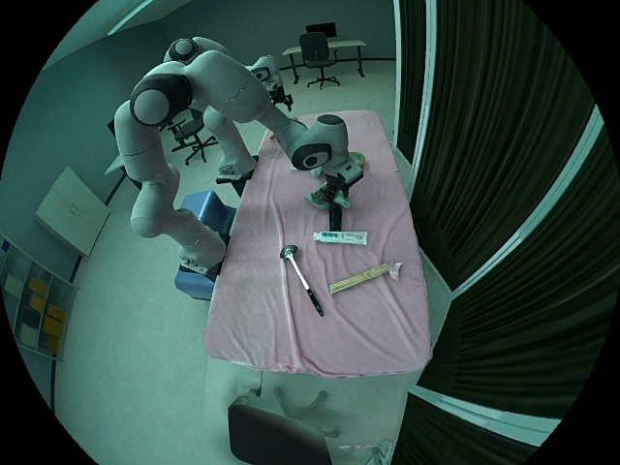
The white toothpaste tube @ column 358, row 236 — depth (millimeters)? About 726 mm.
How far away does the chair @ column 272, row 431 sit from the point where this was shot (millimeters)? About 604 mm.
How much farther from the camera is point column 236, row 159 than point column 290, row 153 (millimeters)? About 407 mm.
